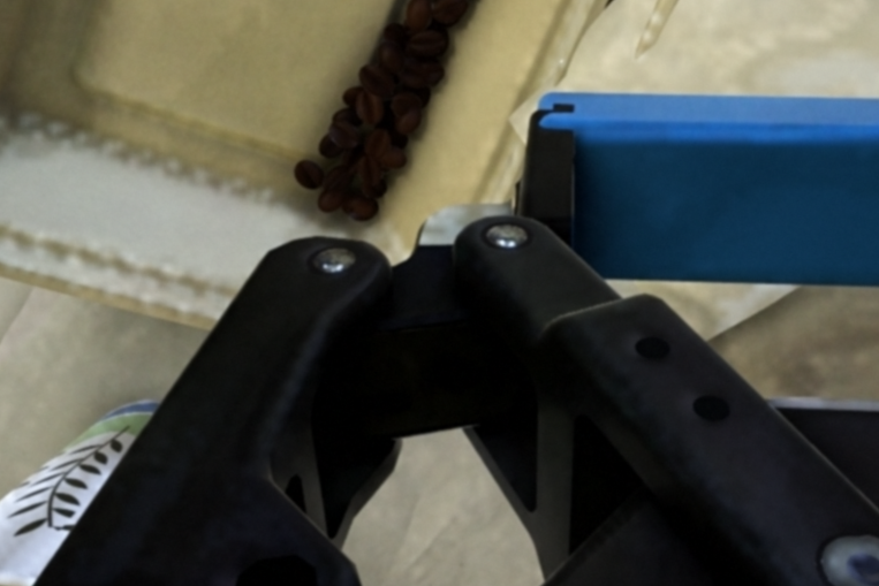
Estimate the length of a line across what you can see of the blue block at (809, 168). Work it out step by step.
Actual span ≈ 3.0 cm
Opposite edges: (806, 285), (811, 96)
Apparent span = √((811 − 806)² + (285 − 96)²) = 189 px
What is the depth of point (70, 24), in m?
0.29
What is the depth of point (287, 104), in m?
0.31
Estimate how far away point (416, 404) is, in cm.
11.8
